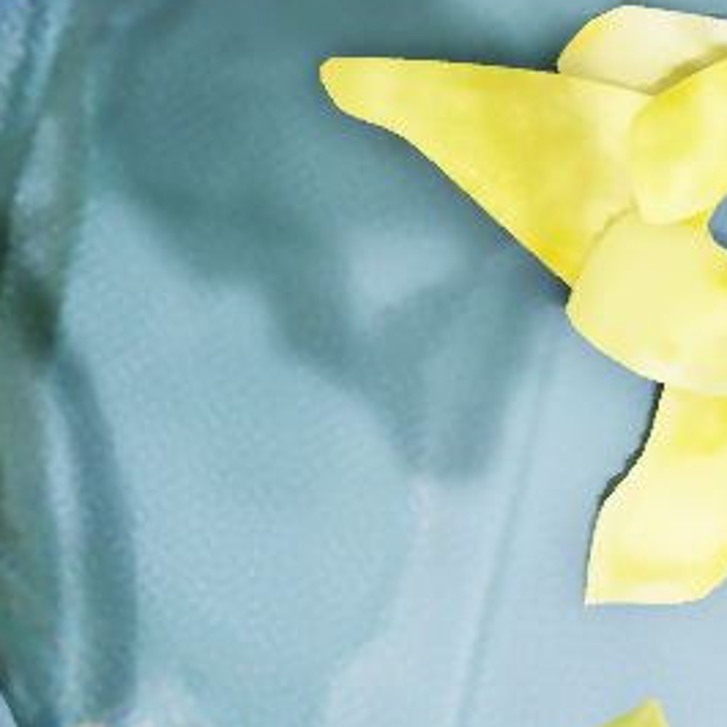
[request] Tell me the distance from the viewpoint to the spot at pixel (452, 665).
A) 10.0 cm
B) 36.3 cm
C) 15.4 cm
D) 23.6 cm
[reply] B
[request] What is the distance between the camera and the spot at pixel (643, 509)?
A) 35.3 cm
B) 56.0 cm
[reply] A
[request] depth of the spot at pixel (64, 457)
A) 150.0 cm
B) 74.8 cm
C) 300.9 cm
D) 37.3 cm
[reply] D
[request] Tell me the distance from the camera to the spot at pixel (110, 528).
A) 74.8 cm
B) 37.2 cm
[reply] B
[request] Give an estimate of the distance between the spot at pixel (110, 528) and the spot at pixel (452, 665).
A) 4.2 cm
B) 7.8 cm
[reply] B
